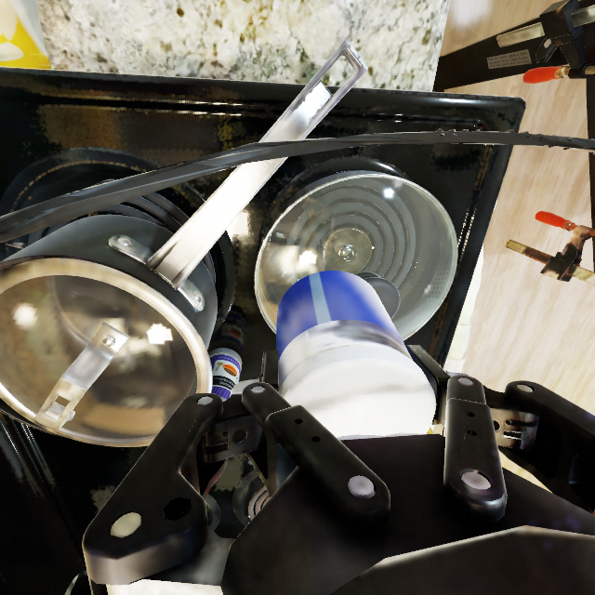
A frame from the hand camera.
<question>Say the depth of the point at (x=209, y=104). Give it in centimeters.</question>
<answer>27.8</answer>
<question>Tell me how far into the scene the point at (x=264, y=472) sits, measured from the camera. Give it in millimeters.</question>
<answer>111</answer>
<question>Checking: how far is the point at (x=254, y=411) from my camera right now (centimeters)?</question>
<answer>10.9</answer>
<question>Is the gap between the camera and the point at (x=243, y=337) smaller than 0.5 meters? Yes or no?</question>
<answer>Yes</answer>
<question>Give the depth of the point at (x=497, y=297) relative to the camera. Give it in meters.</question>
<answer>1.482</answer>
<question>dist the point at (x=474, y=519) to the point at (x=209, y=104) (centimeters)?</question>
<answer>31.7</answer>
